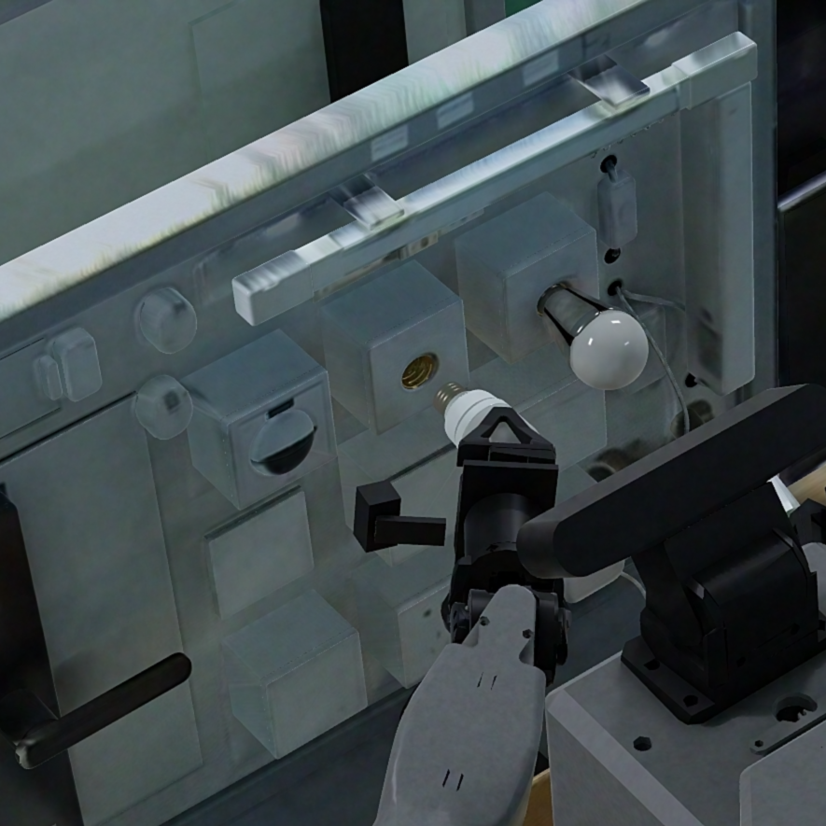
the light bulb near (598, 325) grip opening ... 5 cm
